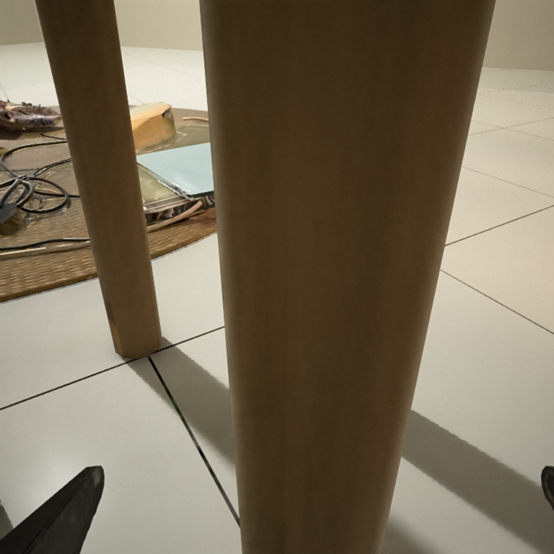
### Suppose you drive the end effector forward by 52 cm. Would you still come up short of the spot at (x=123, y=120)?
No.

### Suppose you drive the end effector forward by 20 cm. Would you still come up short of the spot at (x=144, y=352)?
Yes.

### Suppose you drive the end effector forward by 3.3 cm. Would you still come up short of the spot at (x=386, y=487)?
No.

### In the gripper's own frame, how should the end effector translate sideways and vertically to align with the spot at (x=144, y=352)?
15.9 cm left / 14.9 cm down.

